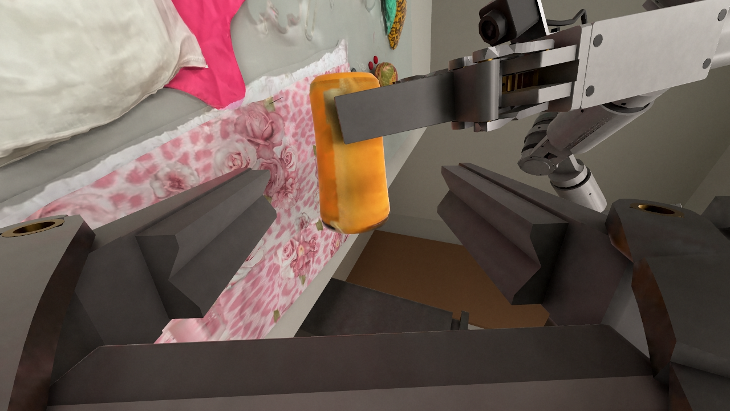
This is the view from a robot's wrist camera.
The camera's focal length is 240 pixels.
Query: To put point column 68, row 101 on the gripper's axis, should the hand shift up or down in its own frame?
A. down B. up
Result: B
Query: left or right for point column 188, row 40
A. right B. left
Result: B
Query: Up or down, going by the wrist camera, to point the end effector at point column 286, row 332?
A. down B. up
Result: A
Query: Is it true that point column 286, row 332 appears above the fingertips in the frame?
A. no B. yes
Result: A
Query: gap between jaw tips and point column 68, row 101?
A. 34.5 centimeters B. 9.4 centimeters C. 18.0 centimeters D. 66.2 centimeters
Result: C
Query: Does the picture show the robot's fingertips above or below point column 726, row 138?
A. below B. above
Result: A
